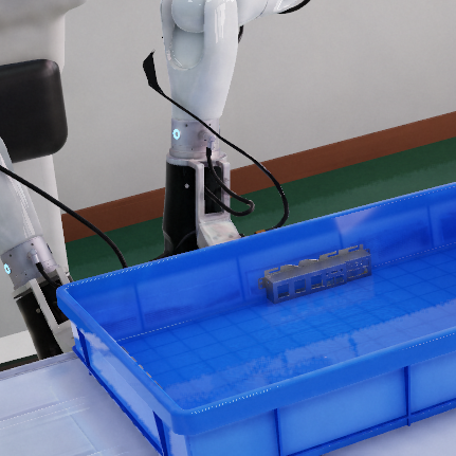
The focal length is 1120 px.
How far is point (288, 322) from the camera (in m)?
1.175
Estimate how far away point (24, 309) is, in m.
1.355
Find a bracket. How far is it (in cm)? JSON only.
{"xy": [363, 260], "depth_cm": 125.8}
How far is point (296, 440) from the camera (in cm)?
90.3
